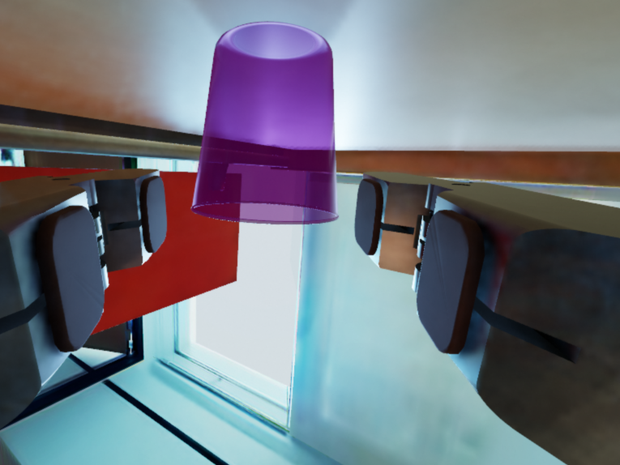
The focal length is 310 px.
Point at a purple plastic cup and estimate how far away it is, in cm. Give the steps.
Position in the image: (259, 115)
Opposite edges: (264, 224), (271, 21)
Apparent size = √((271 − 264)² + (224 − 21)²) = 203 px
Actual size ≈ 8.2 cm
Distance = focal length × actual size / apparent size = 310 × 8.2 / 203 = 12.5 cm
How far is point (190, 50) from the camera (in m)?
0.169
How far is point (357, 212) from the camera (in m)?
0.143
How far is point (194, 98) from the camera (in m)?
0.289
